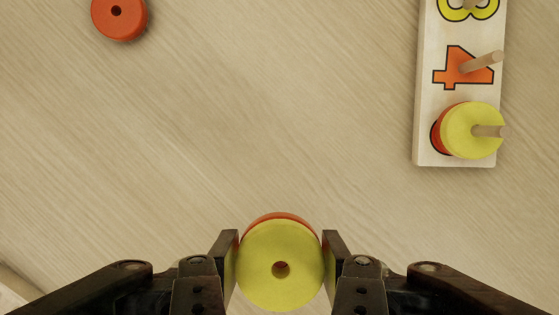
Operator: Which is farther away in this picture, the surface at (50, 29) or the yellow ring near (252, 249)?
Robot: surface at (50, 29)
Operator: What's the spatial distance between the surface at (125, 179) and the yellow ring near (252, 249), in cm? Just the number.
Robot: 16.2
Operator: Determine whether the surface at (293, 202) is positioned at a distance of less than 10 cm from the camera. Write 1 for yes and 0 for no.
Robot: 0
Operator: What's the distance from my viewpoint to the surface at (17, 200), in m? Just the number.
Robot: 0.262
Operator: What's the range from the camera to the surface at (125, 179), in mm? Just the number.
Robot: 259
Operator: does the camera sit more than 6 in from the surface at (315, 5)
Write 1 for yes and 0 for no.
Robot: 1
